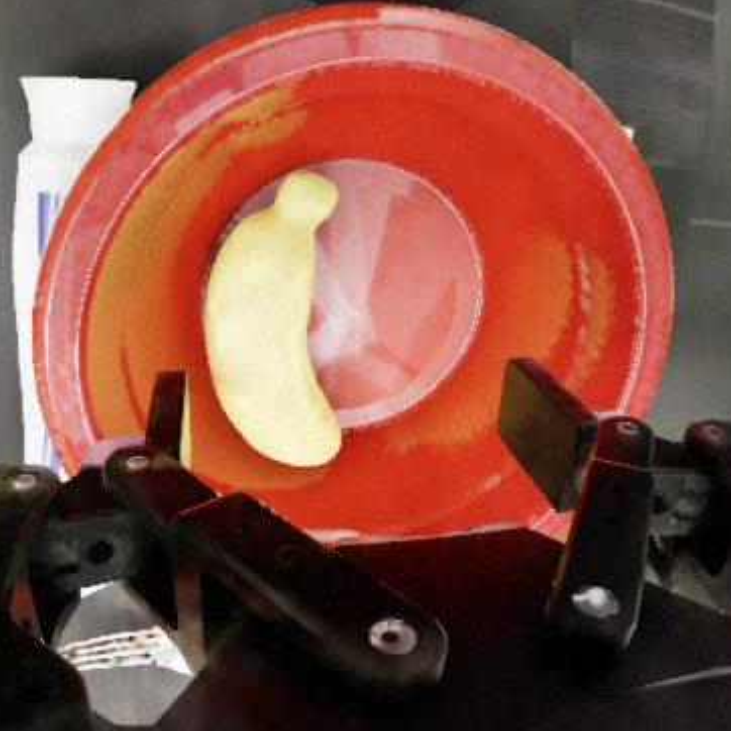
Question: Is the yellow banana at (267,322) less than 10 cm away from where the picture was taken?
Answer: No.

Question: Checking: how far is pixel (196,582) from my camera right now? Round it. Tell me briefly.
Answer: Measured from the camera, pixel (196,582) is 9 cm away.

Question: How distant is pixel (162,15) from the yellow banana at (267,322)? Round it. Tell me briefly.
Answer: Measured point to point, the yellow banana at (267,322) and pixel (162,15) are 9 cm apart.

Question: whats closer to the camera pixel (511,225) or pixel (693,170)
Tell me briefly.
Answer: For pixel (511,225) versus pixel (693,170), closer to the camera is pixel (511,225).

